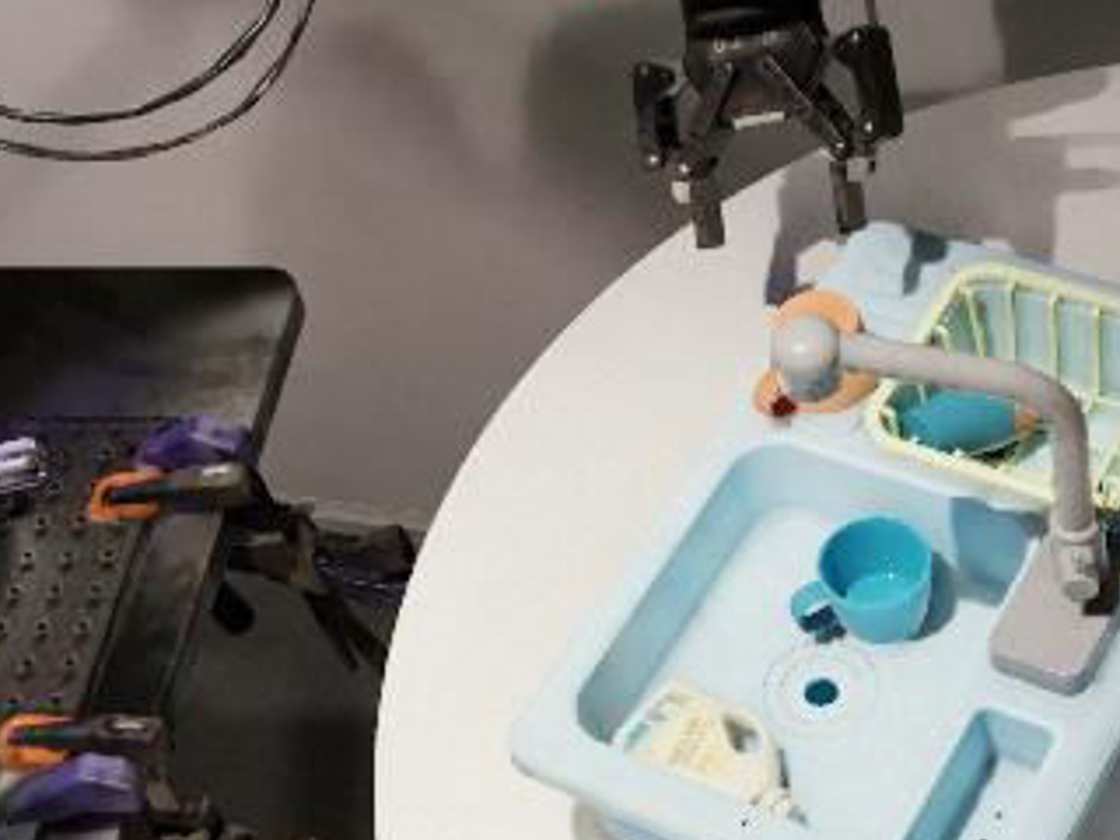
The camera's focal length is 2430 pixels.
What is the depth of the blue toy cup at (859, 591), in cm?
125.4
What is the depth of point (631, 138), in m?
2.229
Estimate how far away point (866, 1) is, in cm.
202.1
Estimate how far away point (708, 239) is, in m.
1.295
